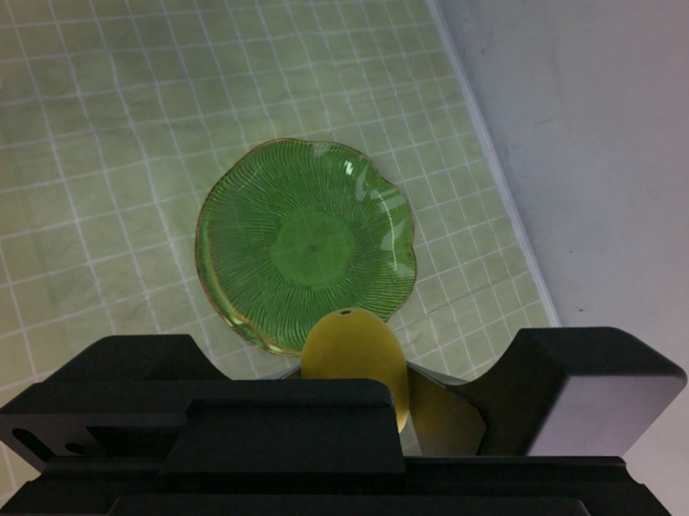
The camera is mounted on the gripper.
**Question:** Looking at this photo, is the point at 489,177 or the green plate located at 352,224 farther from where the picture was taken?
A: the point at 489,177 B: the green plate located at 352,224
**Answer:** A

**Question:** How far from the camera would you say the point at 640,210 is?
A: 23.1 cm B: 34.5 cm
**Answer:** A

**Question:** Tell me how far into the scene the point at 47,273 sits, measured from the camera.
A: 44.4 cm B: 164.0 cm C: 85.3 cm D: 23.1 cm
**Answer:** D

**Question:** More than 10 cm between the camera and the point at 148,54?
A: No B: Yes
**Answer:** B

